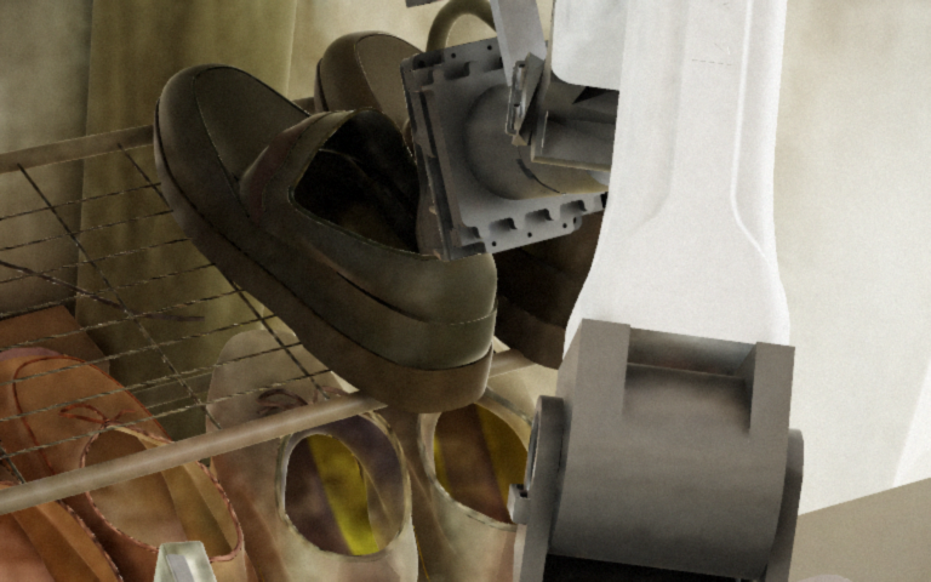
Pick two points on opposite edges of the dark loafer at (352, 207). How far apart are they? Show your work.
Physical span ≈ 11.9 cm
Edge pixels: (264, 305), (408, 146)
Apparent span = √((408 - 264)² + (305 - 146)²) = 215 px
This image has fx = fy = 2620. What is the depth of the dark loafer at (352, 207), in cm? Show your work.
Distance from the camera = focal length · physical span / apparent span = 2620 · 11.9 / 215 = 145.0 cm
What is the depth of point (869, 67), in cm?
135.2
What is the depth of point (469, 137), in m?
1.24
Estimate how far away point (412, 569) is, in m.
1.49
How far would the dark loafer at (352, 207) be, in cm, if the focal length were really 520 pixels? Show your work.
Distance from the camera = focal length · physical span / apparent span = 520 · 11.9 / 215 = 28.8 cm
